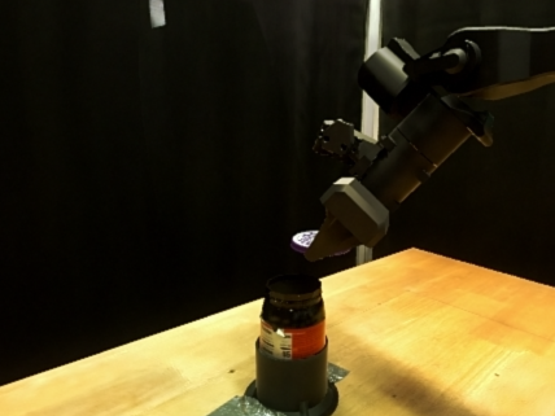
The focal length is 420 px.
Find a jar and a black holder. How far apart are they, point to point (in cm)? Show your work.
Jar: pixel (291, 311), depth ≈ 42.8 cm
Black holder: pixel (302, 402), depth ≈ 43.6 cm
Difference across the image ≈ 9.6 cm
Depth difference = 43.6 − 42.8 = 0.8 cm
Straight-line distance = √(difference across the image² + depth difference²) = √(9.6² + 0.8²) = 9.6 cm
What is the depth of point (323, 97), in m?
1.099
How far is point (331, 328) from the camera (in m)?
0.634
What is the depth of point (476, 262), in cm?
95.3
